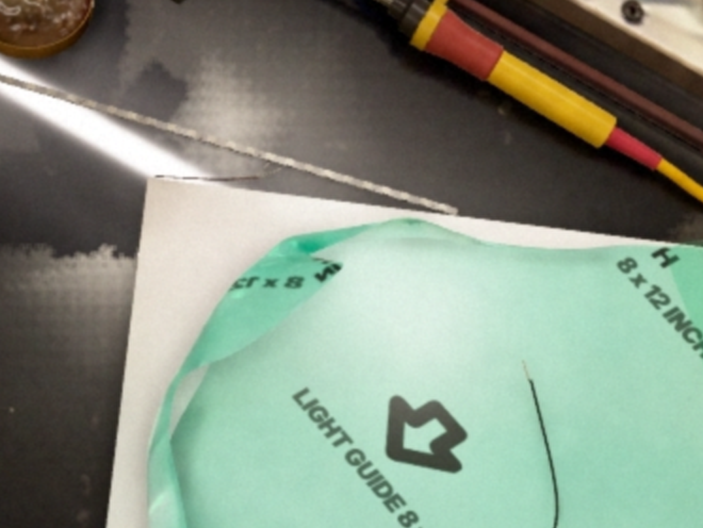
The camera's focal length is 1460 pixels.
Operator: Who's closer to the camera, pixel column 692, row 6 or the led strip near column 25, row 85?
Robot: the led strip near column 25, row 85
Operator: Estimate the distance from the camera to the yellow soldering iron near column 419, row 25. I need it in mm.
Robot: roughly 616 mm
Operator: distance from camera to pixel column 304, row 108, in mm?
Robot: roughly 614 mm
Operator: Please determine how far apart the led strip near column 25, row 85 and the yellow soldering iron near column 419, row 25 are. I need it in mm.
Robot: roughly 165 mm
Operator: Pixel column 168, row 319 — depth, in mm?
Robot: roughly 569 mm
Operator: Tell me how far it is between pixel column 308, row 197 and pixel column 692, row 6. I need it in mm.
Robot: roughly 226 mm
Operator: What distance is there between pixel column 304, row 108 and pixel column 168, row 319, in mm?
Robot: roughly 110 mm
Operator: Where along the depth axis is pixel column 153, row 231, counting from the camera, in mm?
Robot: roughly 580 mm
